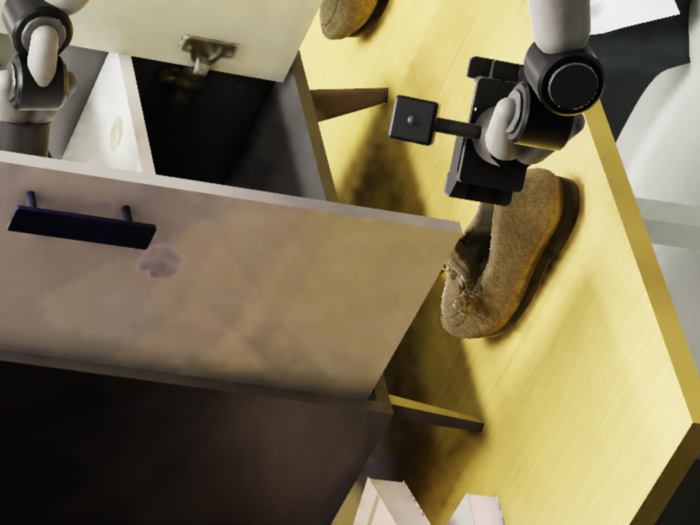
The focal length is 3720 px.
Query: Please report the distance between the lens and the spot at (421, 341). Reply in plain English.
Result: Seen from the camera, the spot at (421, 341) lies at a depth of 13.2 feet.
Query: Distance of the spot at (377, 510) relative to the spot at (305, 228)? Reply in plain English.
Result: The spot at (305, 228) and the spot at (377, 510) are 1.2 feet apart.
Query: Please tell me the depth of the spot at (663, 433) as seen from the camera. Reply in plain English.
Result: The camera's distance to the spot at (663, 433) comes out to 11.4 feet.
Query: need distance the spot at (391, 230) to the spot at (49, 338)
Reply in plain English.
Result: Going straight from the spot at (391, 230) to the spot at (49, 338) covers 1.2 feet.
